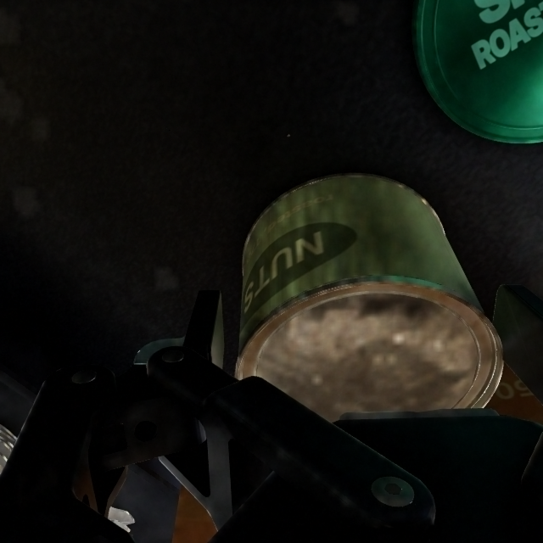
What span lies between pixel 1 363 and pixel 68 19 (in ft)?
0.44

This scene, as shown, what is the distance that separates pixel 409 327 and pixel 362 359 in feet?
0.06

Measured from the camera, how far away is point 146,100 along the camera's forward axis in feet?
0.57

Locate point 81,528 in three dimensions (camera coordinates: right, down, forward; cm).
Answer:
(-2.7, 3.6, 7.1)

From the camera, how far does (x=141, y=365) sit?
4.71 inches

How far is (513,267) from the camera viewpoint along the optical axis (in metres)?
0.22

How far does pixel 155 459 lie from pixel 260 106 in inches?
7.59

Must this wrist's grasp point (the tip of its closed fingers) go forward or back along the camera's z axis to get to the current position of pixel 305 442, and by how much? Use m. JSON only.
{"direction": "back", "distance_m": 0.091}

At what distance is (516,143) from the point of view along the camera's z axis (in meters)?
0.18

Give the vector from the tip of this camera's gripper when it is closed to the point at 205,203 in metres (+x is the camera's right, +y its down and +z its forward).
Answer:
(-0.052, -0.035, 0.026)

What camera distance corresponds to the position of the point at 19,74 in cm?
16.7

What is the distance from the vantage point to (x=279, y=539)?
71 millimetres

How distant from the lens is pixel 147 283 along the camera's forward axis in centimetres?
22.1

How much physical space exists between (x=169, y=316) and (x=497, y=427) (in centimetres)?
16.5

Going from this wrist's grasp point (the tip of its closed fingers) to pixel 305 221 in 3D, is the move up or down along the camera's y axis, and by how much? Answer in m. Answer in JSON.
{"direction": "up", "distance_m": 0.025}

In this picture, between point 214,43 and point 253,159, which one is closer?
point 214,43

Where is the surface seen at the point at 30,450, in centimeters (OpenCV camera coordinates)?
(-4.0, 3.0, 8.6)

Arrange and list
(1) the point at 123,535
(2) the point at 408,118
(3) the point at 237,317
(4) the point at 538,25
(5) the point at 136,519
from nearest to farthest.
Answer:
1. (1) the point at 123,535
2. (4) the point at 538,25
3. (2) the point at 408,118
4. (3) the point at 237,317
5. (5) the point at 136,519

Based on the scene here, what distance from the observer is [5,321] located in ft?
0.76

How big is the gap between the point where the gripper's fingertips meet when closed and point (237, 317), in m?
0.08

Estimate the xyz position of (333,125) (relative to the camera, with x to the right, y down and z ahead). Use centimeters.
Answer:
(2.2, -5.1, 17.8)

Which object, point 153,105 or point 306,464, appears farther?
point 153,105

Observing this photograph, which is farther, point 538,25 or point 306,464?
point 538,25

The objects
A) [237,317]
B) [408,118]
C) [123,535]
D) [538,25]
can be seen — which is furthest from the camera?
[237,317]

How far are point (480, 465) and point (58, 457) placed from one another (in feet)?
0.23

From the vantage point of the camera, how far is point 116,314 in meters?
0.23

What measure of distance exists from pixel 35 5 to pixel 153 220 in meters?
0.08
